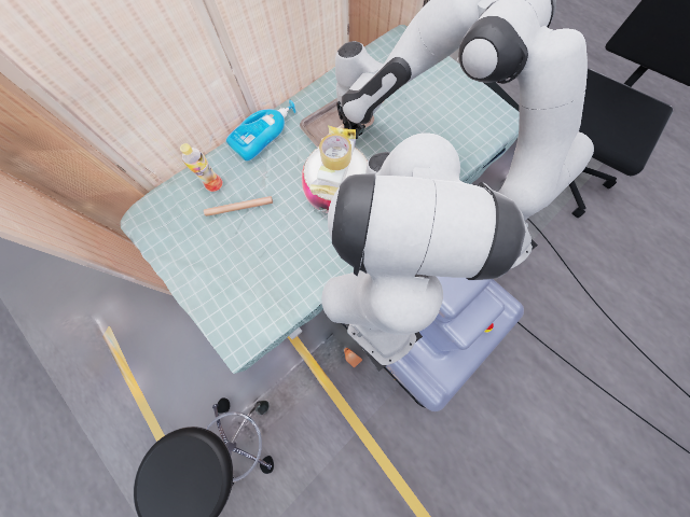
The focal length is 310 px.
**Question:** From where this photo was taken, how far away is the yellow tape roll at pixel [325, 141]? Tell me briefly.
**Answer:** Roughly 36.8 inches from the viewpoint.

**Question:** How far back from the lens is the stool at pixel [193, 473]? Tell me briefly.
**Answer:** The stool at pixel [193, 473] sits about 40.2 inches away.

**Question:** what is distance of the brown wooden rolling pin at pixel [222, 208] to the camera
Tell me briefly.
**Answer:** Estimated at 43.3 inches.

